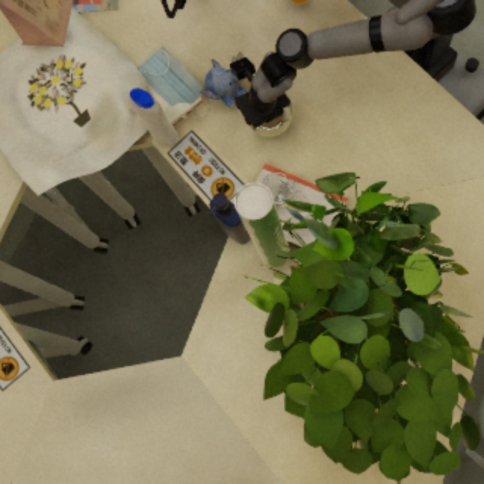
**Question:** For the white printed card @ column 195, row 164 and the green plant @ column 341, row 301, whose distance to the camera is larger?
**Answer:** The white printed card

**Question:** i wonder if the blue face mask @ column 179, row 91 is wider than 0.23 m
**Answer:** No

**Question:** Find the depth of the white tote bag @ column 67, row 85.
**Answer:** 1.68 m

